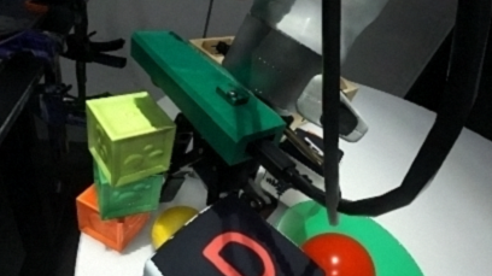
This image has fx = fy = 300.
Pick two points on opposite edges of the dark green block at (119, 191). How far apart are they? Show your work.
Real size ~ 6.7 cm
Endpoints: (95, 188), (158, 198)
Size in pixels = sqrt((158 - 95)**2 + (198 - 188)**2) = 64 px
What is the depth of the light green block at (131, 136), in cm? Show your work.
Real size ~ 7.3 cm
Endpoints: (126, 95), (138, 179)
Size in pixels = sqrt((138 - 126)**2 + (179 - 95)**2) = 85 px
Depth = focal length * real size / size in pixels = 300 * 7.3 / 85 = 25.8 cm
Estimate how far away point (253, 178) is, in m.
0.269
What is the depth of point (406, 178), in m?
0.081
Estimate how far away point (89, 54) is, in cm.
64.6
